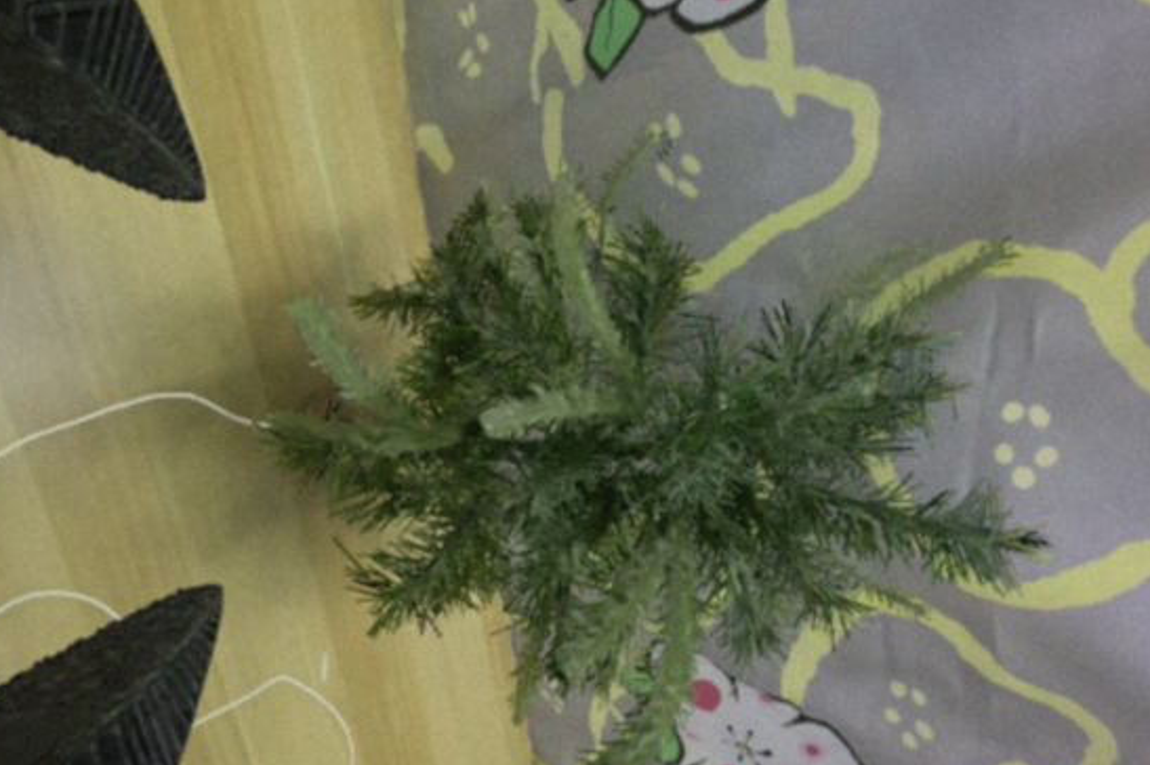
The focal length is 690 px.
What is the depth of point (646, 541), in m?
0.27
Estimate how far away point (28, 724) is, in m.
0.11
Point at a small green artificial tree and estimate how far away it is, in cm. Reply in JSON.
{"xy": [341, 425], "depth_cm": 27.5}
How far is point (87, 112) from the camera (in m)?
0.12
